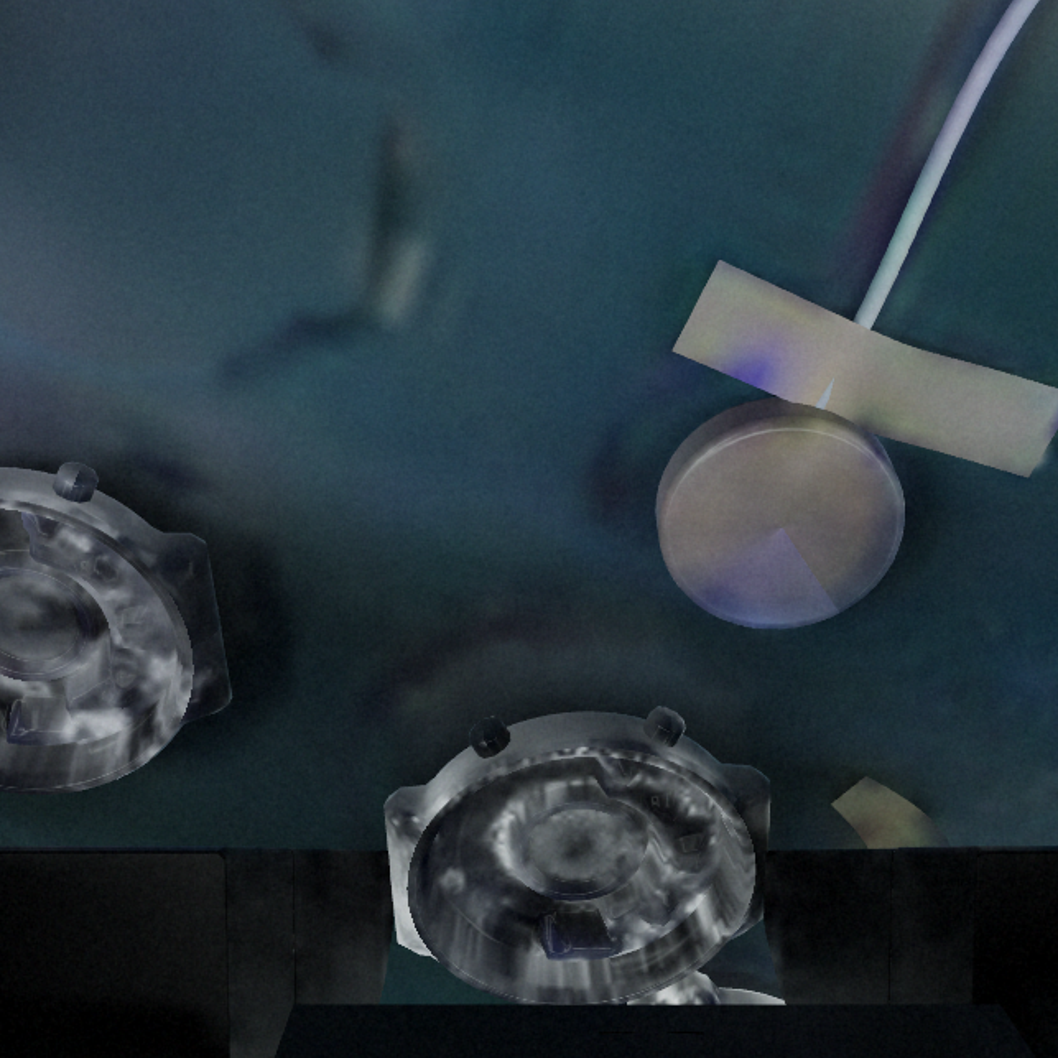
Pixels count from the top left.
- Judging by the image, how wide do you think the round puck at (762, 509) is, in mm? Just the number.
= 30
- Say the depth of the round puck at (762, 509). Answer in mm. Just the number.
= 182
